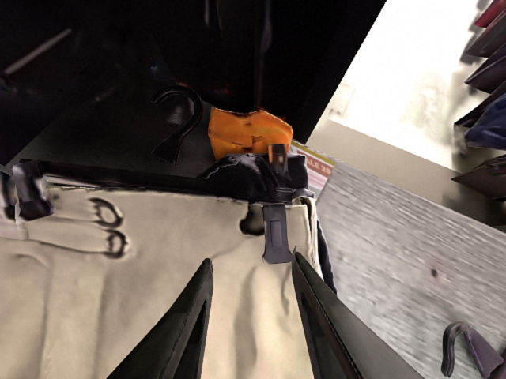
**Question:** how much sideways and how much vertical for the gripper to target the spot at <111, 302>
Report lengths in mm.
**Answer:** 156 mm left and 112 mm down, then it's aligned.

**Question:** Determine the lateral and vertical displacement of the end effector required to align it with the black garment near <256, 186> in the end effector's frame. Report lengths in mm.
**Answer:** Go 7 mm right and 2 mm up.

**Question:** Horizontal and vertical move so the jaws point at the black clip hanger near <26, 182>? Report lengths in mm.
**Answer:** Move the gripper 213 mm left and 13 mm up.

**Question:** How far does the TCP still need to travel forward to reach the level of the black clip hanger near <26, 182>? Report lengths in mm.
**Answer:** It's 81 mm.

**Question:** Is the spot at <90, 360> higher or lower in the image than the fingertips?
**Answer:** The spot at <90, 360> is lower in the image.

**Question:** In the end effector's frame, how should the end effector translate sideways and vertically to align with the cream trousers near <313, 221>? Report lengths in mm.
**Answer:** To line the gripper up with the cream trousers near <313, 221> in its own frame, it should move 71 mm right and 39 mm down.

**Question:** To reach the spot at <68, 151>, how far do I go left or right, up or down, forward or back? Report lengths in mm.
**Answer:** 298 mm left, 2 mm up and 210 mm forward, relative to the hand.

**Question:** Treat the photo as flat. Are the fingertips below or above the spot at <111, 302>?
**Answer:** The fingertips appear above the spot at <111, 302> in the photo.

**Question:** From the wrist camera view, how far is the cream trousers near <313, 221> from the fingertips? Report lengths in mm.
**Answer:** The gap is 111 mm.

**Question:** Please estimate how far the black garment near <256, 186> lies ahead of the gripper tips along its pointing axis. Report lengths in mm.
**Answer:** 86 mm from the fingertips.

